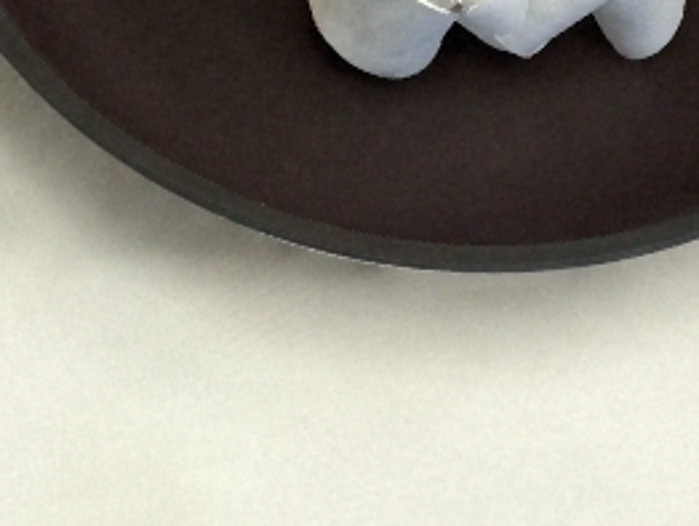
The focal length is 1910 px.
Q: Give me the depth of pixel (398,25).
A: Along the camera's viewing axis, pixel (398,25) is 534 millimetres out.
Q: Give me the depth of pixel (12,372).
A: Along the camera's viewing axis, pixel (12,372) is 522 millimetres out.
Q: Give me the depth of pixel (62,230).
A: Along the camera's viewing axis, pixel (62,230) is 541 millimetres out.
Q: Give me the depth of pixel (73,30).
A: Along the camera's viewing axis, pixel (73,30) is 561 millimetres out.
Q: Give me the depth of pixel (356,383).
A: Along the camera's viewing axis, pixel (356,383) is 528 millimetres out.
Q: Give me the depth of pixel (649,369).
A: Along the camera's viewing axis, pixel (649,369) is 536 millimetres out.
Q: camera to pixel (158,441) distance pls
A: In camera coordinates, pixel (158,441) has a depth of 516 millimetres.
